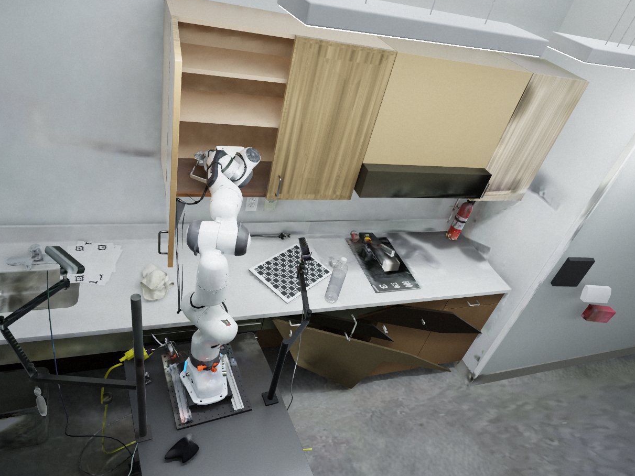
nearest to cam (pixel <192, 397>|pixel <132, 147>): pixel <192, 397>
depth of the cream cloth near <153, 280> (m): 2.18
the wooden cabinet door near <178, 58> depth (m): 1.24
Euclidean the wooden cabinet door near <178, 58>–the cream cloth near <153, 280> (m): 1.23
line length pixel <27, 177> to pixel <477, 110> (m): 2.18
